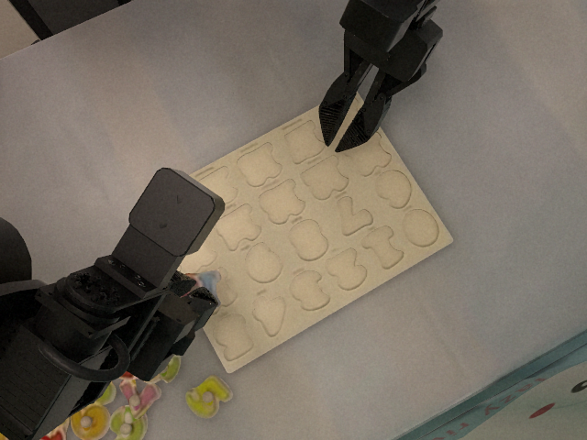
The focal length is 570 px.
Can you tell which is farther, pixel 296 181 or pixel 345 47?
pixel 296 181

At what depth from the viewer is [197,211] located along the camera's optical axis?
364 mm

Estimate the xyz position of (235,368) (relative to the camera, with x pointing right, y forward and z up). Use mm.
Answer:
(-63, 608, -160)

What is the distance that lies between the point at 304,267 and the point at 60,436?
314 millimetres

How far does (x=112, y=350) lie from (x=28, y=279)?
77mm

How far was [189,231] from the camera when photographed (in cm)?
36.5

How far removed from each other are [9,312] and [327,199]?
0.398 m

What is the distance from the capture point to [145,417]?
598mm

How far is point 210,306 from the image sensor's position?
52.9 centimetres

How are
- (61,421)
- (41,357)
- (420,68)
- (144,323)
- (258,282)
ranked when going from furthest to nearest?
(258,282), (420,68), (144,323), (61,421), (41,357)

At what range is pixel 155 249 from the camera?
1.210 feet

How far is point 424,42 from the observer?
1.721 feet

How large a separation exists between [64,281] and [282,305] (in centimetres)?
33.4

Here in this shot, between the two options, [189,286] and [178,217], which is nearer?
[178,217]

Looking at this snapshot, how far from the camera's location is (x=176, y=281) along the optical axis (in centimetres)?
53.4

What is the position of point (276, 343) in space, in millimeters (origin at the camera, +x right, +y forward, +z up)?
(-18, 614, -134)

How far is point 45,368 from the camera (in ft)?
1.013

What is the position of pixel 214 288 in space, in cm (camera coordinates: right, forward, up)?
(-8.4, 59.9, -7.2)

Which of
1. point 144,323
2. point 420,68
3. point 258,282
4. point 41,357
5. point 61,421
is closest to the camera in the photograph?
point 41,357

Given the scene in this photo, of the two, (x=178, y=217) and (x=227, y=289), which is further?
(x=227, y=289)

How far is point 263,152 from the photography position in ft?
2.184

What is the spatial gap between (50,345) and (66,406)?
0.055m

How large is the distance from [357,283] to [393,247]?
5.8cm
